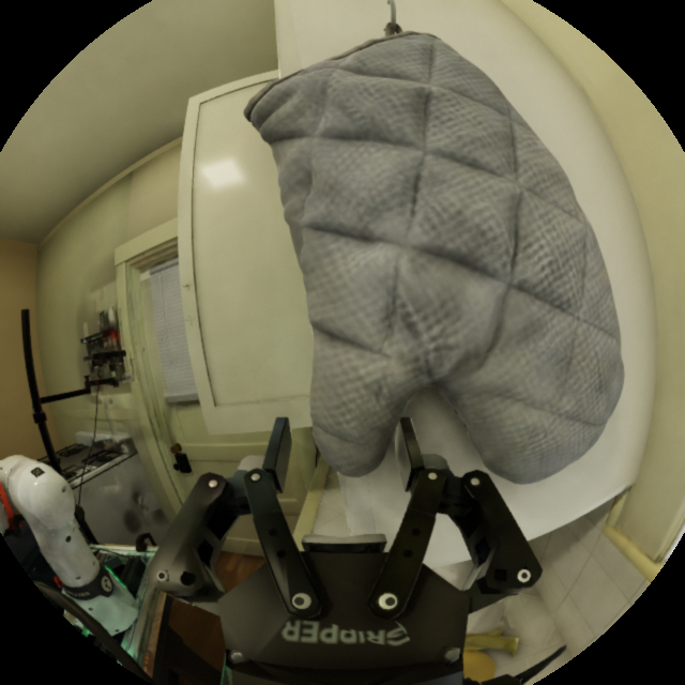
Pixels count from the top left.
Point the gripper at point x=358, y=36: going by the camera picture, up or down?
up
What is the remaining forward travel for the fingers to reach point x=441, y=87? Say it as you would aloud.
twenty-three millimetres
How far should the hand move laterally to line up with point x=441, y=87? Say it as you would aloud.
right fifty-one millimetres
L/R offset to point x=414, y=75 from the tips? Say it as you would aloud.
right thirty-seven millimetres
How far forward of the tool tip is point x=414, y=75, along the tool axis? Say it as you would aloud.
twenty-five millimetres
